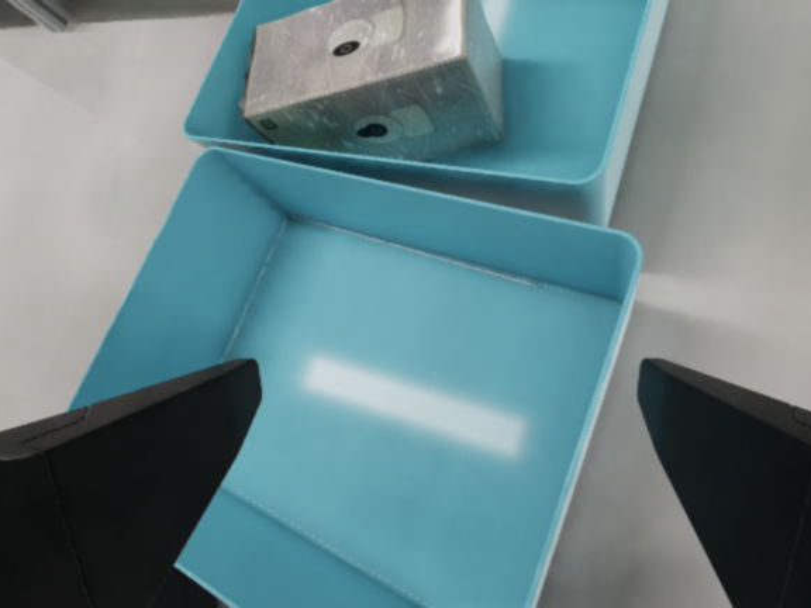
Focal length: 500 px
Quick one: is the spot at pixel (641, 546) leftward of the tool tip? No.
Tell me the distance between the camera and the spot at pixel (679, 41). 366 mm.
is the spot at pixel (679, 41) on the gripper's right side Yes.
Find the depth of the spot at pixel (290, 232). 429 mm.
